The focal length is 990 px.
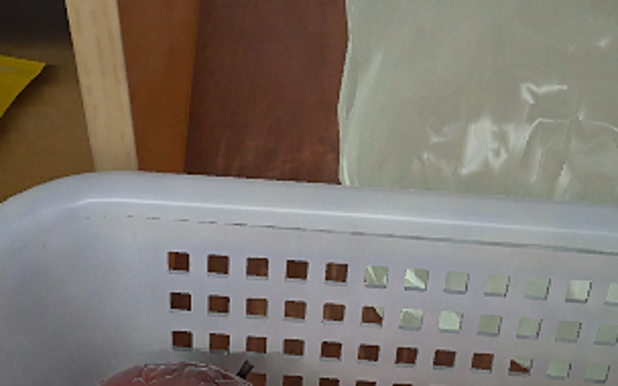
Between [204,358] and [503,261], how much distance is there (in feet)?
0.287

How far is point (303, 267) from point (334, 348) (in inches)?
1.46

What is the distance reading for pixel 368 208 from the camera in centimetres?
25.0

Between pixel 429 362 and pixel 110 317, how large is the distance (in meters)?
0.088

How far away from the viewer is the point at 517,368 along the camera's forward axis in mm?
346

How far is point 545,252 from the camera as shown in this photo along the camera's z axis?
0.251 m

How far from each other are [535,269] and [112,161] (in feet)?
0.374

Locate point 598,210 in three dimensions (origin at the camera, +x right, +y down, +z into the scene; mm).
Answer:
(73, 4, 251)

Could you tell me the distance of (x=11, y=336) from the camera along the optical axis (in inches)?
9.69

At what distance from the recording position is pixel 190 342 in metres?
0.349

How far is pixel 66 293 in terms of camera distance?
0.850 ft

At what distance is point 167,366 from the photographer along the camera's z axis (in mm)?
243

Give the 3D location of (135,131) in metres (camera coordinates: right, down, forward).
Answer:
(-0.045, -0.016, 0.258)

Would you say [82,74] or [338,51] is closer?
[82,74]

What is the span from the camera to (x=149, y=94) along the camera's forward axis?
0.287 metres

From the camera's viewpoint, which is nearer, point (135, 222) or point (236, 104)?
point (135, 222)

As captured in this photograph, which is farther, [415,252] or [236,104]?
[236,104]

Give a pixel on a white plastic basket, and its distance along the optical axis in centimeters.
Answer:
(88, 305), 26.4 centimeters
